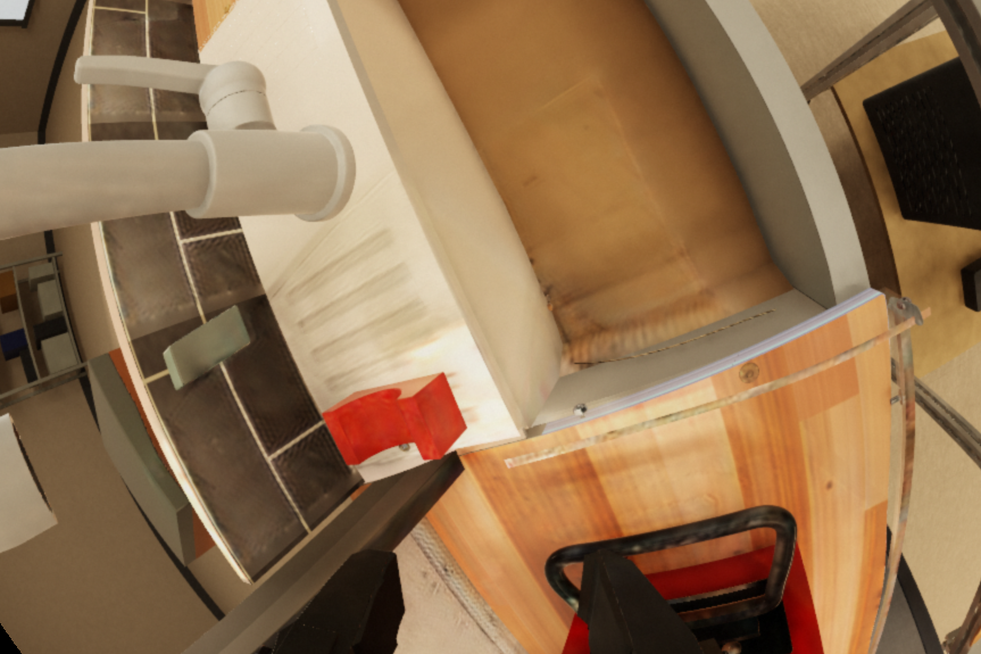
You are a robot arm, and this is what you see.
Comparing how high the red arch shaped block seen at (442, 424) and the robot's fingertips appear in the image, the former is higher.
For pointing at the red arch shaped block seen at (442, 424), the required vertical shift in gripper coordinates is up.
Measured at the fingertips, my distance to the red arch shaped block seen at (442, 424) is 8 cm.
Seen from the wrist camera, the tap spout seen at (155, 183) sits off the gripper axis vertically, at 11 cm up.
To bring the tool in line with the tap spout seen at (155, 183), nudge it left.
